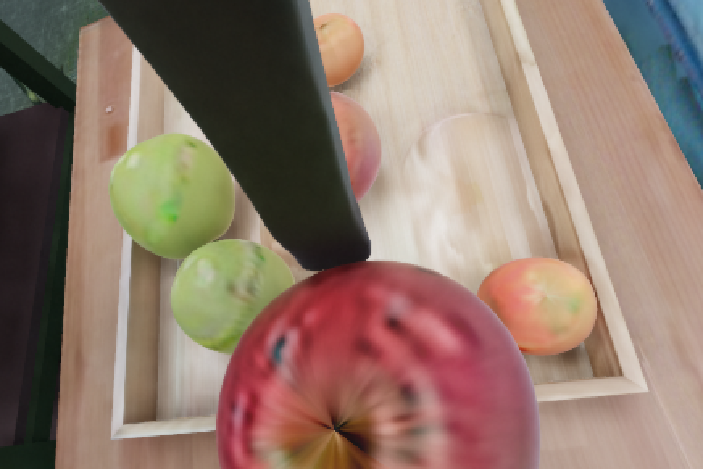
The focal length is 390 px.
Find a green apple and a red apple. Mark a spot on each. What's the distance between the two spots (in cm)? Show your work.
Green apple: pixel (171, 187), depth ≈ 23.3 cm
Red apple: pixel (329, 461), depth ≈ 7.3 cm
Offset across the image ≈ 12.4 cm
Depth offset = 23.3 - 7.3 = 16.0 cm
Total distance = √(offset across the image² + depth offset²) = √(12.4² + 16.0²) = 20.2 cm
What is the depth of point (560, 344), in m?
0.19
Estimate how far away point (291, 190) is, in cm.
7.3
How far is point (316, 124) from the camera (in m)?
0.06
